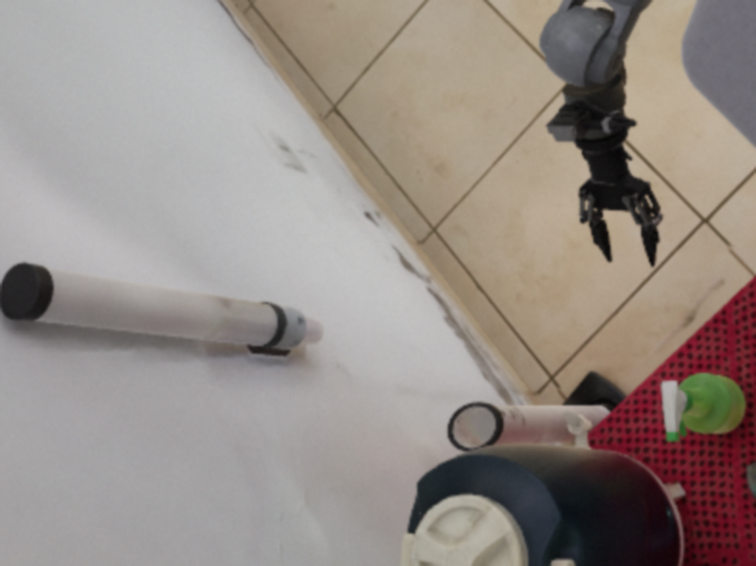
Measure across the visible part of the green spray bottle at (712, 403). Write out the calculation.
True size ≈ 7.9 cm
Opposite edges: (712, 375), (712, 433)
Apparent size = 433 − 375 = 58 px
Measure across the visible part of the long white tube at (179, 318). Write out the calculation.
True size ≈ 6.5 cm
Opposite edges: (177, 336), (184, 290)
Apparent size = √((184 − 177)² + (336 − 290)²) = 47 px
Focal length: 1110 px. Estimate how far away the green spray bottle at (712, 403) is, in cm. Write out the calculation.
Distance = focal length × true size ÷ apparent size = 1110 × 7.9 ÷ 58 = 151.2 cm
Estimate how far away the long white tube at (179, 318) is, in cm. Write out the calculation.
Distance = focal length × true size ÷ apparent size = 1110 × 6.5 ÷ 47 = 153.5 cm
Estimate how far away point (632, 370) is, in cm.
247.5
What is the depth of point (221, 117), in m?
2.506
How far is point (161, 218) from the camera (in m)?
1.912
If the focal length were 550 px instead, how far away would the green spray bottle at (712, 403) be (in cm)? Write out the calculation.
Distance = focal length × true size ÷ apparent size = 550 × 7.9 ÷ 58 = 74.9 cm
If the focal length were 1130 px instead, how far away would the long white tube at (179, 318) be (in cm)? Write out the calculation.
Distance = focal length × true size ÷ apparent size = 1130 × 6.5 ÷ 47 = 156.3 cm
